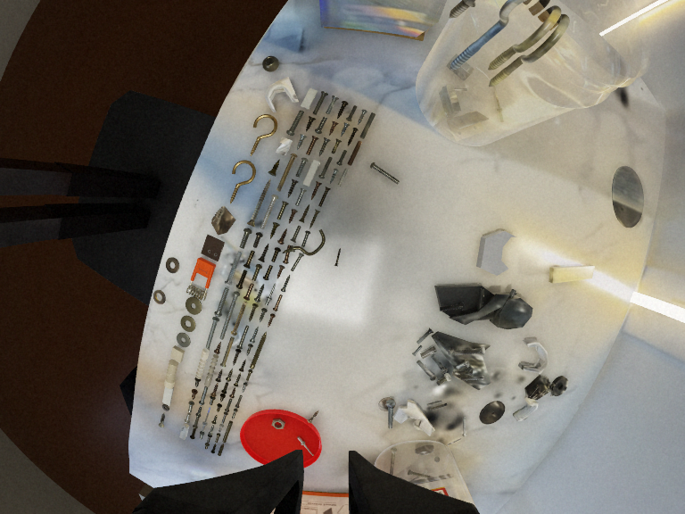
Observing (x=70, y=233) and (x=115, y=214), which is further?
(x=115, y=214)

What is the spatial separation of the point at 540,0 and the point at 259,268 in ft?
1.003

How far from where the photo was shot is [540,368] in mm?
312

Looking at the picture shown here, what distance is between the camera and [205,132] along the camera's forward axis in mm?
744

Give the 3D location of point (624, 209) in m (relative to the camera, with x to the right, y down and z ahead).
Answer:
(0.393, -0.066, 0.293)

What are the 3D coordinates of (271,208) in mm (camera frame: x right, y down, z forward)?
(-69, -47, 291)

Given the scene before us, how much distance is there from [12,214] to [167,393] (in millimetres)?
449

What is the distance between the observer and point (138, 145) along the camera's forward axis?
0.744 m

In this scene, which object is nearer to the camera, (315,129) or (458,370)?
(315,129)

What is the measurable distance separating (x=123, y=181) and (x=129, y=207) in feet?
0.495

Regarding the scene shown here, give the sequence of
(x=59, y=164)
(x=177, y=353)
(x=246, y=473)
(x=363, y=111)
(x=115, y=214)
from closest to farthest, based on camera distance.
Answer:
1. (x=246, y=473)
2. (x=363, y=111)
3. (x=177, y=353)
4. (x=59, y=164)
5. (x=115, y=214)

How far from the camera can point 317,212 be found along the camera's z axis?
292 mm

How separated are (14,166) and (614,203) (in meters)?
0.912

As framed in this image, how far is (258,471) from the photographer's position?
0.067 meters

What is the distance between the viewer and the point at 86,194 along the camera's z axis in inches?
18.82

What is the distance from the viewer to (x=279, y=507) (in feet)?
0.262

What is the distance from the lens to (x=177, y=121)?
73.7 cm
